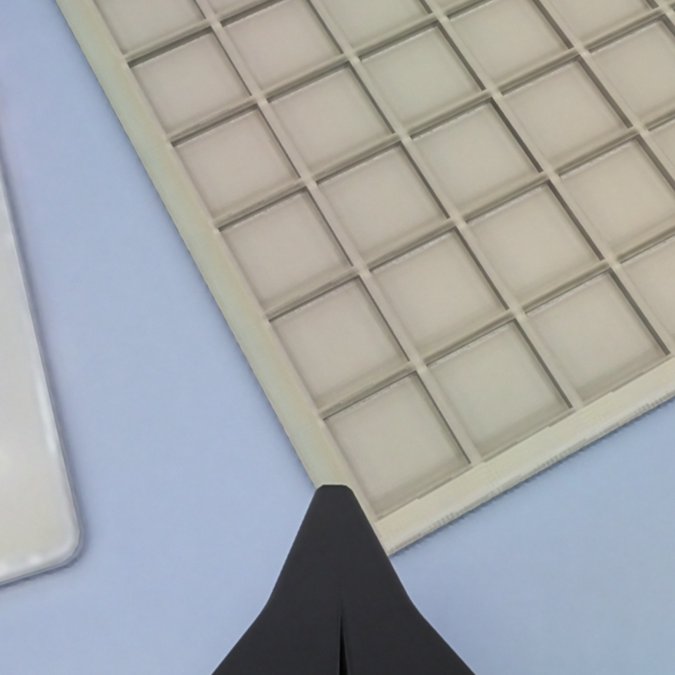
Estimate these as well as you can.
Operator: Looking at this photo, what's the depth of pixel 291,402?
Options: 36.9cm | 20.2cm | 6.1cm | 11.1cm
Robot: 20.2cm
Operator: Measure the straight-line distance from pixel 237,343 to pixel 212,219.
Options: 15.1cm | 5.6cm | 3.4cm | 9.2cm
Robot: 3.4cm
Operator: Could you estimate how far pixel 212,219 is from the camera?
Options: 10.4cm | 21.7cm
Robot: 21.7cm
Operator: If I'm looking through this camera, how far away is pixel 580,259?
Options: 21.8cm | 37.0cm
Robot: 21.8cm
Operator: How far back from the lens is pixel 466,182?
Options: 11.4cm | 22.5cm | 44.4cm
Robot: 22.5cm
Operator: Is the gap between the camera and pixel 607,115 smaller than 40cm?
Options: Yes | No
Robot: Yes
